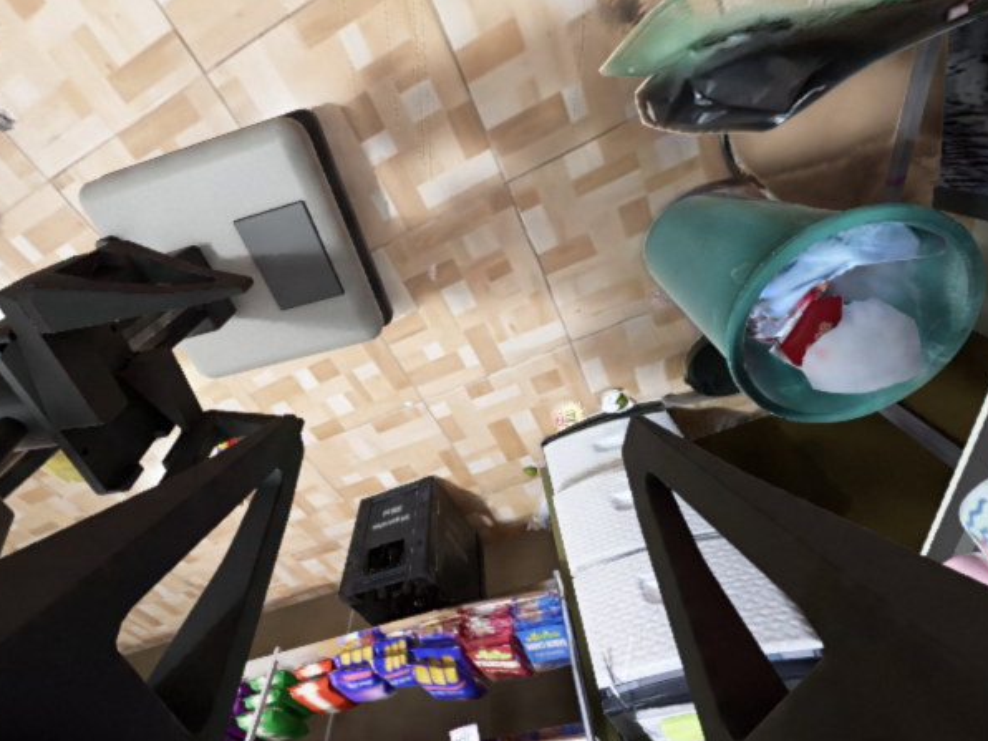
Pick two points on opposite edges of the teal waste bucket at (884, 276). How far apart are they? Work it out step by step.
Real size ~ 34.5 cm
Edge pixels: (805, 422), (819, 209)
Apparent size = sqrt((819 - 805)**2 + (422 - 209)**2) = 213 px
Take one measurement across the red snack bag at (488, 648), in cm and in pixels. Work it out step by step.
Real size ~ 13.4 cm
Edge pixels: (469, 655), (520, 638)
Apparent size = sqrt((520 - 469)**2 + (655 - 638)**2) = 54 px
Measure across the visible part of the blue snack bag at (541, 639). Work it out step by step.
Real size ~ 17.0 cm
Edge pixels: (533, 600), (547, 669)
Apparent size = sqrt((547 - 533)**2 + (669 - 600)**2) = 70 px
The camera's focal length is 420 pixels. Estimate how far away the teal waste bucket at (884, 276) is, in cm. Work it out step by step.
Distance = focal length * real size / apparent size = 420 * 34.5 / 213 = 68.0 cm
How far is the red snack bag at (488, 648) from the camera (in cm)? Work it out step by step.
Distance = focal length * real size / apparent size = 420 * 13.4 / 54 = 104.2 cm
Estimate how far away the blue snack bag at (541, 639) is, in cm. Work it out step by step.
Distance = focal length * real size / apparent size = 420 * 17.0 / 70 = 102.0 cm
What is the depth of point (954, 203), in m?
0.921
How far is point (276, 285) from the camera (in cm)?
87.1
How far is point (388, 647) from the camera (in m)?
1.171
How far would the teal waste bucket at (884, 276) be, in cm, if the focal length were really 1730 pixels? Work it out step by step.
Distance = focal length * real size / apparent size = 1730 * 34.5 / 213 = 280.2 cm
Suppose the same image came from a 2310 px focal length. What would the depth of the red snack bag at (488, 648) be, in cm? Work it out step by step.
Distance = focal length * real size / apparent size = 2310 * 13.4 / 54 = 573.2 cm
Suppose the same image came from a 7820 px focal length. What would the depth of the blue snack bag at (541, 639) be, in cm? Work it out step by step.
Distance = focal length * real size / apparent size = 7820 * 17.0 / 70 = 1899.1 cm
